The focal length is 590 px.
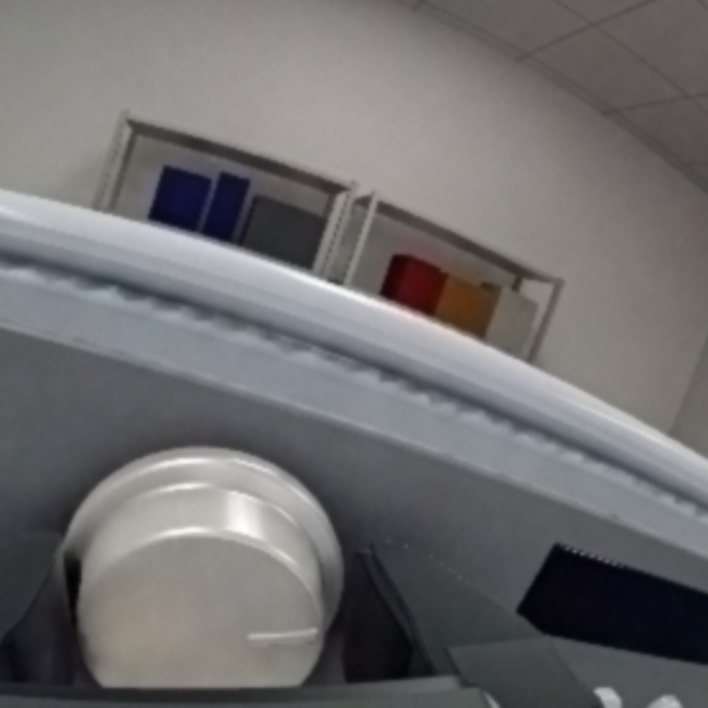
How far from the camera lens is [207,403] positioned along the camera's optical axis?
91mm

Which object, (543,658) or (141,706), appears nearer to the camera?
(141,706)

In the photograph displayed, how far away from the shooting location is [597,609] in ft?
0.39

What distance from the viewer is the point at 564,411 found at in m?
0.11

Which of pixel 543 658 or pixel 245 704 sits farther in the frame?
pixel 543 658

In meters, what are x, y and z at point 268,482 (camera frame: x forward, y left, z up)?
(0.089, 0.013, -0.020)

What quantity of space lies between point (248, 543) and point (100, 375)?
35mm

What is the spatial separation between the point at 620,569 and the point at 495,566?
3.4 centimetres

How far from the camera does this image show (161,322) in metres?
0.09

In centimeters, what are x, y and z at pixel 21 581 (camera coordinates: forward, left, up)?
(6.2, 4.2, -2.8)

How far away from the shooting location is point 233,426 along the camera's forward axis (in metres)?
0.09

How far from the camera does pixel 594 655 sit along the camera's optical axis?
0.410ft

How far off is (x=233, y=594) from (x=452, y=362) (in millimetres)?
52

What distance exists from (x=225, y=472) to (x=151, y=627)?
2.6 centimetres

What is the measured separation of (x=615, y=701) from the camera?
12.7cm

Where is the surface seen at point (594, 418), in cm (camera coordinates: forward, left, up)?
(11.0, -4.8, -1.1)

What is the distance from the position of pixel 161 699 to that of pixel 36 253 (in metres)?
0.08

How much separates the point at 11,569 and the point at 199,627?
0.096 ft

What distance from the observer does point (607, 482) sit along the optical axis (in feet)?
0.38

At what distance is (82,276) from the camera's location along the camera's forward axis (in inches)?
3.37
